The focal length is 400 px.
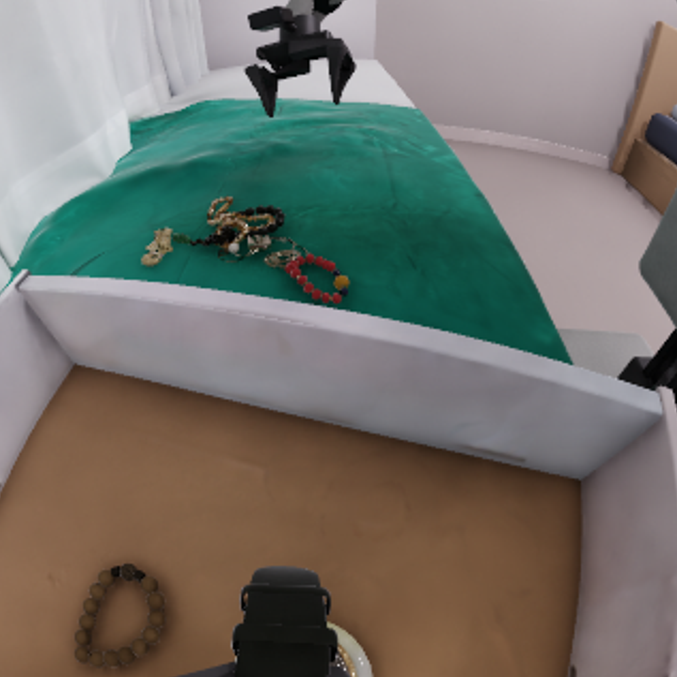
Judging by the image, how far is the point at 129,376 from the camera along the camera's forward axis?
318 mm

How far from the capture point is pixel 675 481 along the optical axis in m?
0.15

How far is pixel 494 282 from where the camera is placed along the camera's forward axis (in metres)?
0.40

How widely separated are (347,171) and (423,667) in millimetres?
599

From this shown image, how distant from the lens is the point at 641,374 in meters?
0.54

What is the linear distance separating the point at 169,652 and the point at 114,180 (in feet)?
2.22

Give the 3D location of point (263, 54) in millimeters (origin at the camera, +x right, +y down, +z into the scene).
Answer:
(-102, -398, 460)

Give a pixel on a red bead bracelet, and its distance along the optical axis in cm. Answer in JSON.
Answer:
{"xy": [289, 268], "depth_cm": 39.1}

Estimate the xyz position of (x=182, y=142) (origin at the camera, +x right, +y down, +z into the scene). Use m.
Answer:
(-0.313, -0.412, 0.722)

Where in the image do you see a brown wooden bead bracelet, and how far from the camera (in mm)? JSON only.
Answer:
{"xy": [97, 594], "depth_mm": 187}

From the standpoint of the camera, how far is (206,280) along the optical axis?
41.1cm

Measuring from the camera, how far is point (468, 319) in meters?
0.36

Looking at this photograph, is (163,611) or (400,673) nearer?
(400,673)

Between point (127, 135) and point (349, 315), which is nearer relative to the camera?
point (349, 315)

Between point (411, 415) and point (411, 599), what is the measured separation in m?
0.12

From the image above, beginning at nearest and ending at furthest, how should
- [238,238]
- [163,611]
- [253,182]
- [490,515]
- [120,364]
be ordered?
1. [163,611]
2. [490,515]
3. [120,364]
4. [238,238]
5. [253,182]

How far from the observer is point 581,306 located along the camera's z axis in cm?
105.6

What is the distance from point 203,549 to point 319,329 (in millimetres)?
157

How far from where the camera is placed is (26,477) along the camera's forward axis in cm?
25.1
